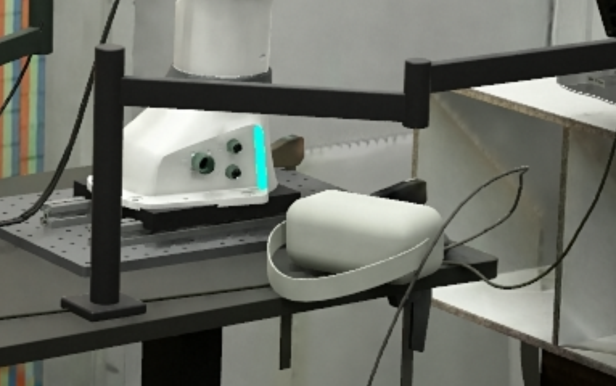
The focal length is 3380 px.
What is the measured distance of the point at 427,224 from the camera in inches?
146.09

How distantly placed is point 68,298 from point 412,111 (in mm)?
425

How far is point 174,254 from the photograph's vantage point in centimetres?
377.9

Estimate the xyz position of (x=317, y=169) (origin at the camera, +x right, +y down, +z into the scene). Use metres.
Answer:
(0.015, -0.037, 5.323)

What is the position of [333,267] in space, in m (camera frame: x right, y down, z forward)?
(0.028, 0.083, 3.739)

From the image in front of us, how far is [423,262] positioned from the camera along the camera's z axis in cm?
369.0

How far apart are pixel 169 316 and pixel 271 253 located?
206 millimetres

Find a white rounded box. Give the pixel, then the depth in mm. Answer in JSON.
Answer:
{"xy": [348, 232], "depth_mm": 3714}

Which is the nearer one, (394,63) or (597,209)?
(597,209)

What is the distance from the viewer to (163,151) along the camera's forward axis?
12.524 ft

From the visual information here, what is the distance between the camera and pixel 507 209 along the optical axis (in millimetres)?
4675

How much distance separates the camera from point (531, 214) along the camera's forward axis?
4705 millimetres

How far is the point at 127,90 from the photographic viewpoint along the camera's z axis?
3.521m

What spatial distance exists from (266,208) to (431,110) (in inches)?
28.39

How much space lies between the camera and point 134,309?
3.577 m

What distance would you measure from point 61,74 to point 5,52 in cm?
71.4

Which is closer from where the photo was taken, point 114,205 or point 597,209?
point 114,205
